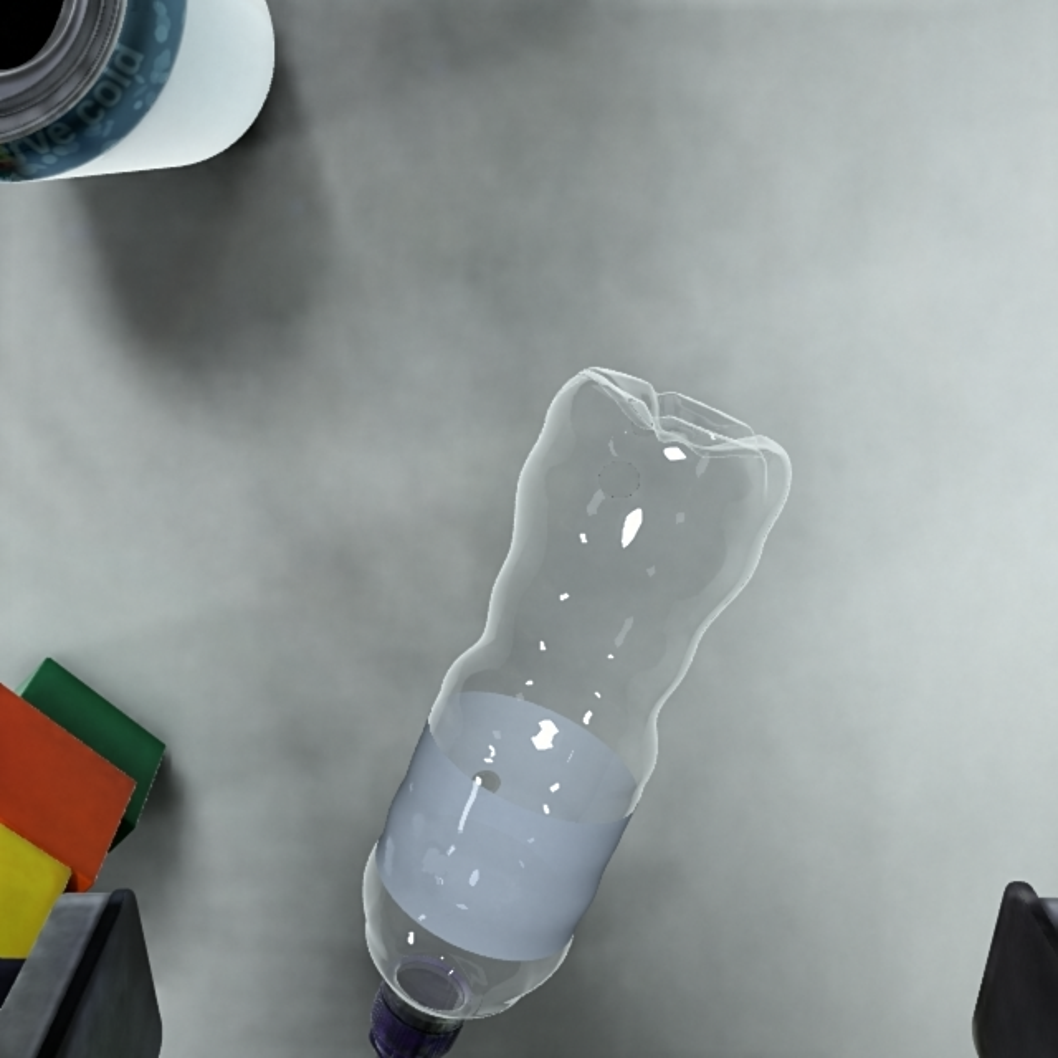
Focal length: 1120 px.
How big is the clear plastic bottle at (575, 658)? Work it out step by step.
Actual size ≈ 20.9 cm
Endpoints: (418, 1011), (692, 398)
Size in pixels = sqrt((692 - 418)^2 + (1011 - 398)^2) = 671 px
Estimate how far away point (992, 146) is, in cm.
35.0
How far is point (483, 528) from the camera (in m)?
0.37
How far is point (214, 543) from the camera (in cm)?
36.2
